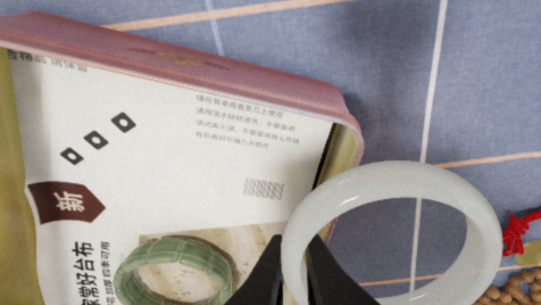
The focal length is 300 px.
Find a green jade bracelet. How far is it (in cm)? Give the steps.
Location: (214, 261)
Endpoints: (112, 283), (231, 283)
Apparent size = 231 - 112 = 119 px
Actual size ≈ 7.0 cm
Distance from the camera = focal length × actual size / apparent size = 300 × 7.0 / 119 = 17.6 cm
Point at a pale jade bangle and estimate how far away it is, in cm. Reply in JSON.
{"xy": [300, 227], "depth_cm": 9.2}
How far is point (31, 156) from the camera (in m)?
0.148
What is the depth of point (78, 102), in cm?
14.1
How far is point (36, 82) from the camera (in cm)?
13.5
